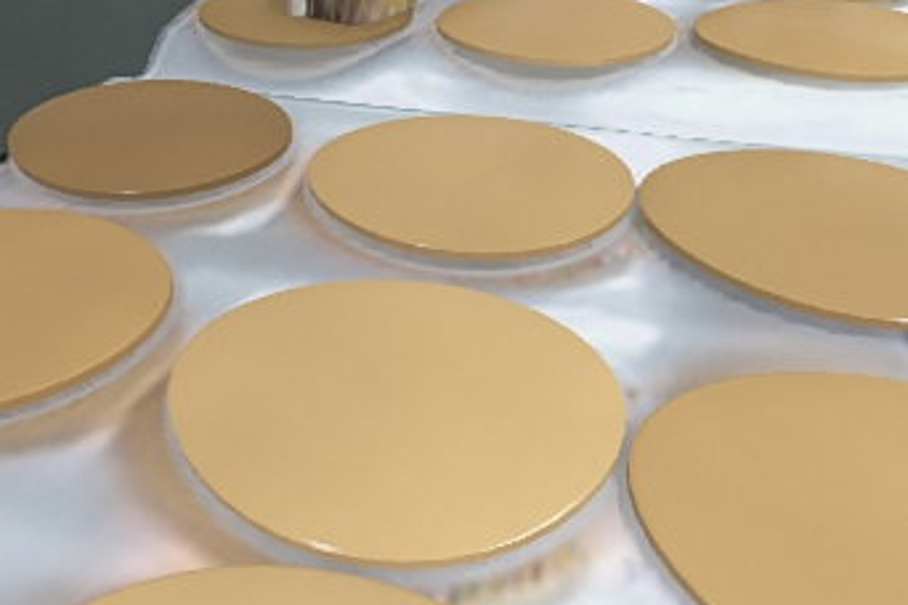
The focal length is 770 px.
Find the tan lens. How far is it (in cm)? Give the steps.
Pixel: (311, 441)
Opposite edges: (172, 424), (623, 424)
Span in the image = 623 - 172 = 451 px
True span ≈ 4.6 cm
Depth = focal length × true span / span in the image = 770 × 4.6 / 451 = 7.9 cm
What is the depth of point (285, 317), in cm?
9.1
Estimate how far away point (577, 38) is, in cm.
15.2
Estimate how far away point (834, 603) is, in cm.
6.2
